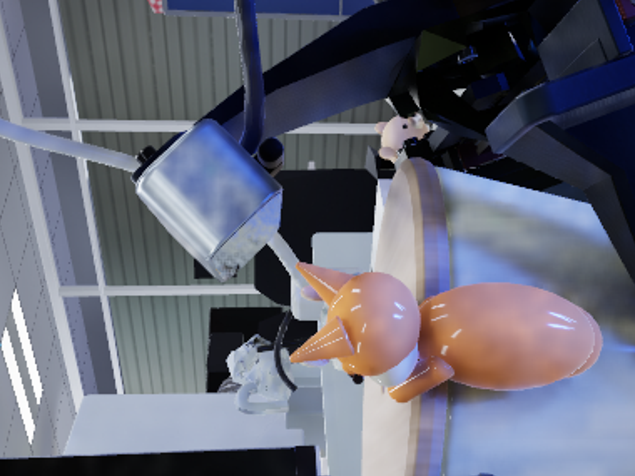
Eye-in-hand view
Straight-line distance, the surface at (625, 64) to the surface at (239, 124): 92 millimeters.
Of the surface at (462, 294) and the surface at (441, 15), the one nearer the lens is the surface at (462, 294).
Between the surface at (622, 109) and the surface at (239, 124), the lens is nearest to the surface at (622, 109).
